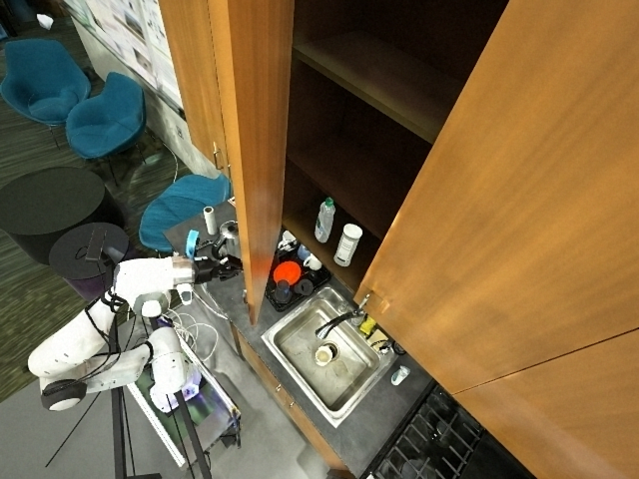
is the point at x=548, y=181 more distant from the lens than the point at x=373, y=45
nope
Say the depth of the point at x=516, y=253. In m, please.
0.586 m
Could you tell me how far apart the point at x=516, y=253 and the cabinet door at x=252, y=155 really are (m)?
0.536 m
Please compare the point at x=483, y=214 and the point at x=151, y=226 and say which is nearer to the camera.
the point at x=483, y=214
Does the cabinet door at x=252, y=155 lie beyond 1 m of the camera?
nope
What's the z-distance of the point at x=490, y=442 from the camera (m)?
1.303 m
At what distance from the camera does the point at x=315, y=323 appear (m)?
1.741 m
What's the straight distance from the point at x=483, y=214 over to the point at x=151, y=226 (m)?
2.428 m
